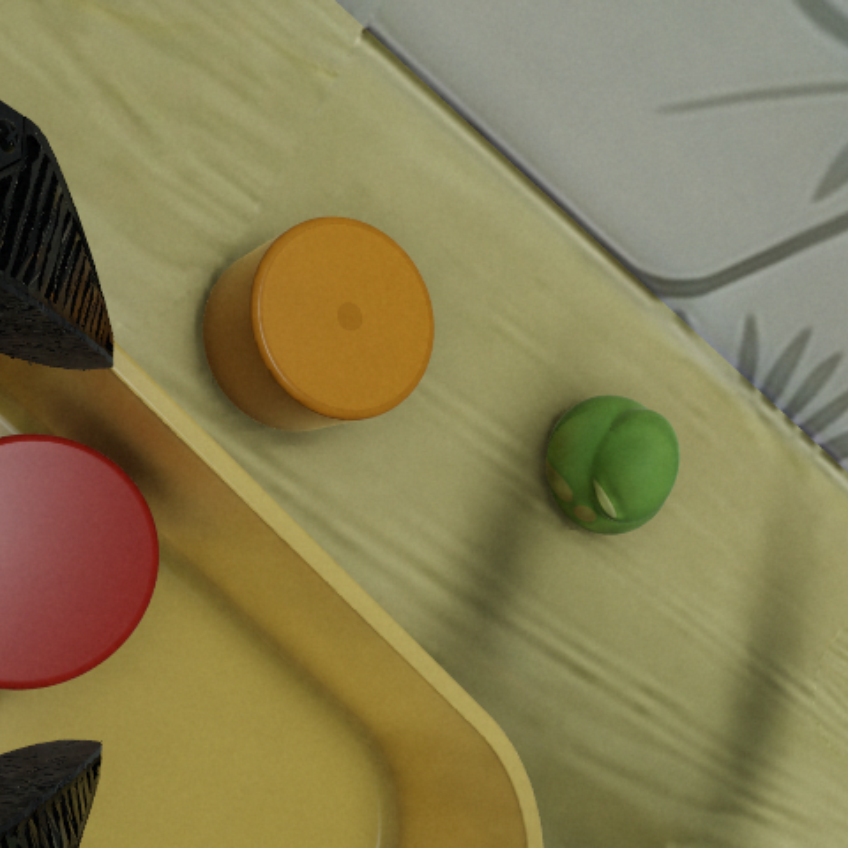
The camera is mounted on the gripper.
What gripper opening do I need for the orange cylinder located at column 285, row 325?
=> 6.3 cm
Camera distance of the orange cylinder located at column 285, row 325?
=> 26.2 cm
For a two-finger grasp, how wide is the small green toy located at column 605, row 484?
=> 4.3 cm
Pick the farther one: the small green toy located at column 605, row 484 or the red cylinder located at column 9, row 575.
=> the small green toy
